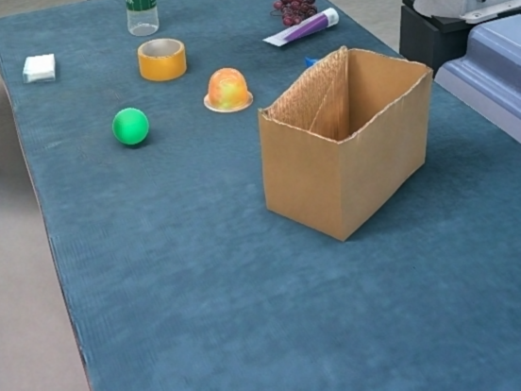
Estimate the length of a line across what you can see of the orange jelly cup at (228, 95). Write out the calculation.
Actual span ~ 7.7 cm
Edges: (228, 68), (228, 112)
Span in pixels = 112 - 68 = 44 px
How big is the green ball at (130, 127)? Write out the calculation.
Actual span ~ 5.8 cm
Edges: (130, 108), (130, 144)
Span in pixels = 144 - 108 = 36 px
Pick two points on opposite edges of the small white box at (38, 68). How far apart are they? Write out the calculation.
Actual span ~ 6.0 cm
Edges: (23, 70), (54, 67)
Span in pixels = sqrt((54 - 23)**2 + (70 - 67)**2) = 31 px
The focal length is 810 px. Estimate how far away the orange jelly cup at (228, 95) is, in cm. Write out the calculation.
Distance from the camera = focal length * actual span / span in pixels = 810 * 7.7 / 44 = 141.8 cm
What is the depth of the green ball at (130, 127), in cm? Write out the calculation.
Distance from the camera = focal length * actual span / span in pixels = 810 * 5.8 / 36 = 130.5 cm
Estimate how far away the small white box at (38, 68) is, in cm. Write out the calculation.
Distance from the camera = focal length * actual span / span in pixels = 810 * 6.0 / 31 = 156.8 cm
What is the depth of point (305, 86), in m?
1.143
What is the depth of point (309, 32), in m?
1.605
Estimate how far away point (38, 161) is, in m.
1.328
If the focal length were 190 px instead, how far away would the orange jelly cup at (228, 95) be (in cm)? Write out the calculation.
Distance from the camera = focal length * actual span / span in pixels = 190 * 7.7 / 44 = 33.2 cm
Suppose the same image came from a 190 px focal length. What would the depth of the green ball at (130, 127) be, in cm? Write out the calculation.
Distance from the camera = focal length * actual span / span in pixels = 190 * 5.8 / 36 = 30.6 cm
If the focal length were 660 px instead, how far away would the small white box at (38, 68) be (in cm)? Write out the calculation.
Distance from the camera = focal length * actual span / span in pixels = 660 * 6.0 / 31 = 127.7 cm
